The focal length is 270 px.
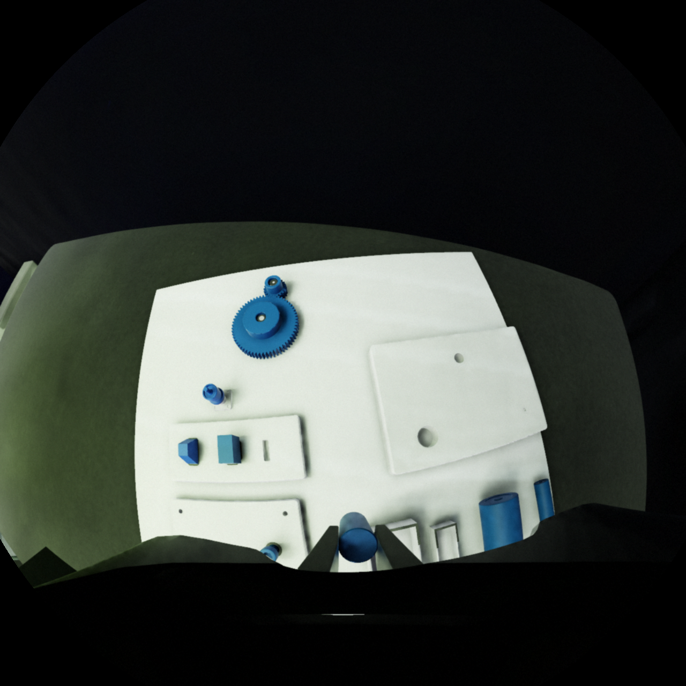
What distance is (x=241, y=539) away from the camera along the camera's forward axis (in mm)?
158

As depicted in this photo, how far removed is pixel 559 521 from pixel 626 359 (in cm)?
45.3

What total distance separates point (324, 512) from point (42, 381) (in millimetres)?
427

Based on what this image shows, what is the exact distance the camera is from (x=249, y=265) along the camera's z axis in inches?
11.29

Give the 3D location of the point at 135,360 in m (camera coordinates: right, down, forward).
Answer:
(-0.224, 0.019, 0.235)

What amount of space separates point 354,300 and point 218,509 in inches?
8.64

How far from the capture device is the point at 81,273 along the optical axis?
298 millimetres

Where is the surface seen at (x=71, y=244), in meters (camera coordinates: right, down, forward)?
(-0.570, -0.208, 0.339)

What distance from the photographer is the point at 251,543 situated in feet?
0.52

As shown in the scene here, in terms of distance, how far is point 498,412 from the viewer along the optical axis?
7.77 inches

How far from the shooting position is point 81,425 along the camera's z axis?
19.8cm

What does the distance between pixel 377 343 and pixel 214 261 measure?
214 mm

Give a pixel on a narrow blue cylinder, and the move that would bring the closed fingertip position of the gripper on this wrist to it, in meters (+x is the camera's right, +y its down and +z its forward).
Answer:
(543,487), offset (0.168, 0.039, 0.065)

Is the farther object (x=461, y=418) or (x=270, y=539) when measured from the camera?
(x=461, y=418)

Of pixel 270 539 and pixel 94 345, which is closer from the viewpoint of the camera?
pixel 270 539

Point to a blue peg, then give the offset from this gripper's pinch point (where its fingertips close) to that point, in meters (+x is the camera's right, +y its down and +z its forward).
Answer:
(360, 546), offset (0.002, -0.003, -0.013)

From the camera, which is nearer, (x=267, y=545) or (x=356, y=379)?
(x=267, y=545)

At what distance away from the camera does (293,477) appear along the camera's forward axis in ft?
0.60

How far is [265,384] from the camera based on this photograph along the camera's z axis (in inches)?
8.73
